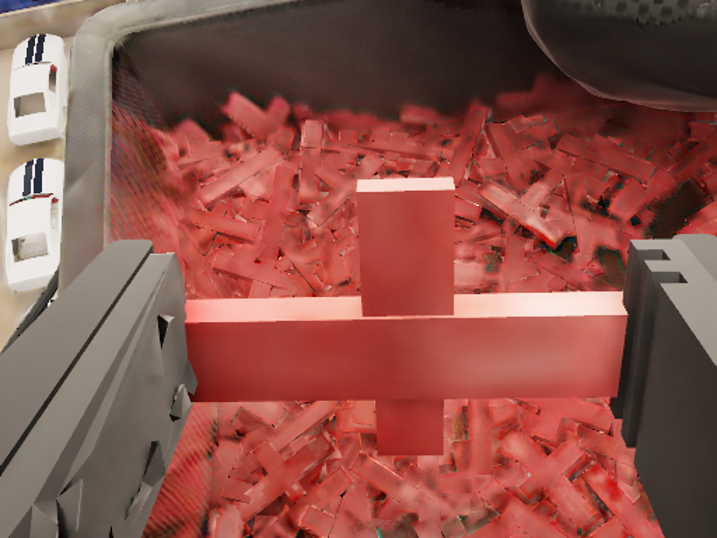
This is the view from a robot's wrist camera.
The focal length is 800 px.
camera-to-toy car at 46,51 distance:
79.0 centimetres
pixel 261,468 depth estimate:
30.4 centimetres
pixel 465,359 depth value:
6.7 centimetres
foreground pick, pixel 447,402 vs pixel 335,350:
pixel 335,350
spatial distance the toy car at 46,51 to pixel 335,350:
81.6 centimetres
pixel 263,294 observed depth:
32.5 centimetres
